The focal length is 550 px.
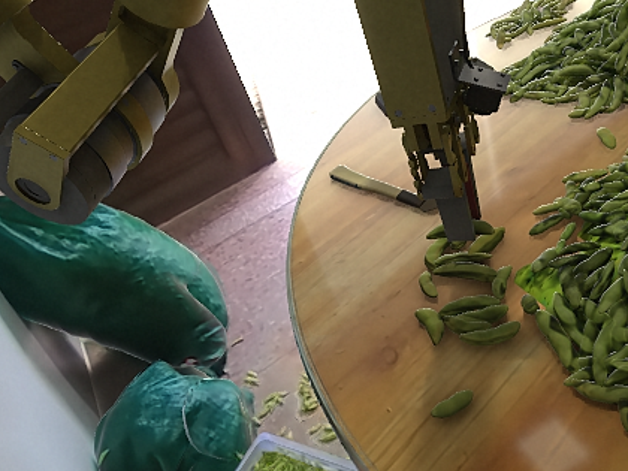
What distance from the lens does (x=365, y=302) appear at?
19.31 inches

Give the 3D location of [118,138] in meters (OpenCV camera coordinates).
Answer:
(-0.139, -0.069, 0.418)

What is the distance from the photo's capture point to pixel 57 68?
403 millimetres

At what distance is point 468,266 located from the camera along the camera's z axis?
469mm

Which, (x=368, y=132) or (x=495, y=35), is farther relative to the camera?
(x=495, y=35)

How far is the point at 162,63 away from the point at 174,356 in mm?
1140

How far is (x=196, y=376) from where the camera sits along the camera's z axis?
4.375 feet

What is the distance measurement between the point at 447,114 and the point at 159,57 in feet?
0.742

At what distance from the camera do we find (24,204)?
422 mm

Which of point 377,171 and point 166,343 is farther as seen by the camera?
point 166,343

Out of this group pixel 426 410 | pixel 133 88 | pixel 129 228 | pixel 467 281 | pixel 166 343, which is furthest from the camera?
pixel 129 228

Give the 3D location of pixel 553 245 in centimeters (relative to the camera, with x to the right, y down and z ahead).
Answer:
(20.9, 0.9, 46.5)

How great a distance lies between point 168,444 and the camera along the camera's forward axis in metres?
1.209

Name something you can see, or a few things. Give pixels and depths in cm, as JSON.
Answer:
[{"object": "loose edamame pod", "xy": [507, 334], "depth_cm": 39.8}, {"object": "large green sack", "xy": [109, 299], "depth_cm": 146.6}]

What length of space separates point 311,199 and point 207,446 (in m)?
0.734

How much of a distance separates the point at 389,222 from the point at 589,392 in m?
0.286

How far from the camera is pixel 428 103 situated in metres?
0.358

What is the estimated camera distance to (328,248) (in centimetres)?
57.8
